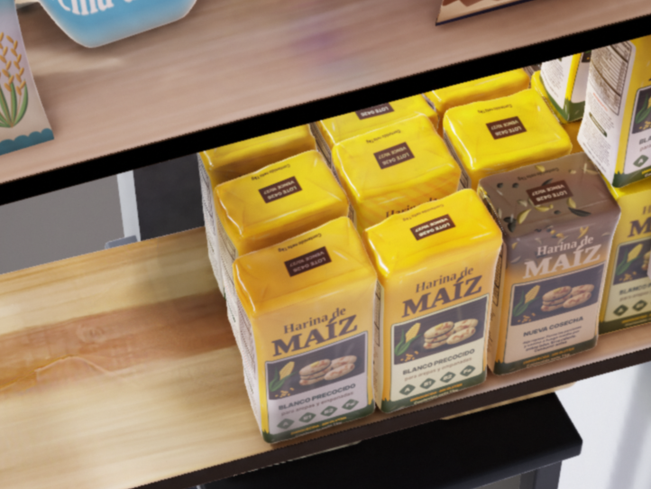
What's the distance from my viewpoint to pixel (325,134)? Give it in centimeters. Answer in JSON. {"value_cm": 165}
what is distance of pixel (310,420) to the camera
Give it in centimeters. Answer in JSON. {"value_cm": 162}
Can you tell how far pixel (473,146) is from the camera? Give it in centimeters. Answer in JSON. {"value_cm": 161}
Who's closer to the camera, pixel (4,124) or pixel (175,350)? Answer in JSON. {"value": "pixel (4,124)"}
